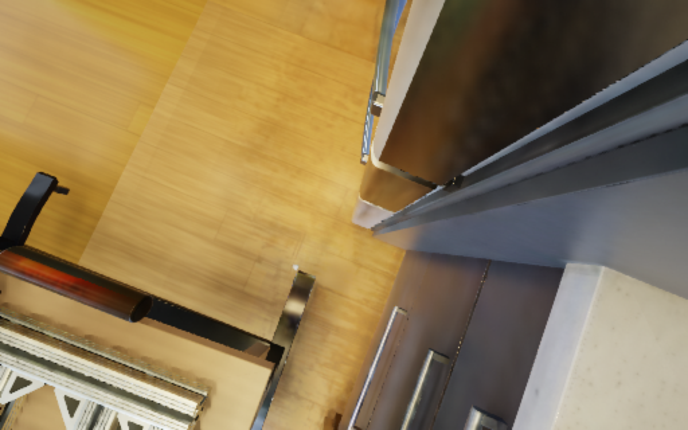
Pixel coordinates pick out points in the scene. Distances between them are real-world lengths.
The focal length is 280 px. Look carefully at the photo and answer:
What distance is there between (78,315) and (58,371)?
0.216ft

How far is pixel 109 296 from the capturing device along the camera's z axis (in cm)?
32.5

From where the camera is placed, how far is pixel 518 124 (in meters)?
0.136

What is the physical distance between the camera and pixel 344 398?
108.2 centimetres

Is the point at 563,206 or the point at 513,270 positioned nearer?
the point at 563,206

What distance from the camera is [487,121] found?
0.144 meters

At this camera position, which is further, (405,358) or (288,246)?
(288,246)

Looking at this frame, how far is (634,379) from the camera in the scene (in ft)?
0.727

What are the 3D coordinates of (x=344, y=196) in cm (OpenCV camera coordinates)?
(0.3, -7.5, 115.8)

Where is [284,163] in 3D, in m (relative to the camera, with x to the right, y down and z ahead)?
(-0.250, -0.216, 1.173)

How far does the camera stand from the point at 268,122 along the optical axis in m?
1.191

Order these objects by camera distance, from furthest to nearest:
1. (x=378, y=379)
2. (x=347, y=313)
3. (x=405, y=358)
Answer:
1. (x=347, y=313)
2. (x=378, y=379)
3. (x=405, y=358)

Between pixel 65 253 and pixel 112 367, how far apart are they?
1.203 m

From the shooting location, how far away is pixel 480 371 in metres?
0.362

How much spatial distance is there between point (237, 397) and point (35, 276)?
27.3 centimetres

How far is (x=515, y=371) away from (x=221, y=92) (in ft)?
4.408

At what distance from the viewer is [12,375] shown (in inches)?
12.29

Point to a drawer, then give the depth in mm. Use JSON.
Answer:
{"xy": [432, 317], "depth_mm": 574}
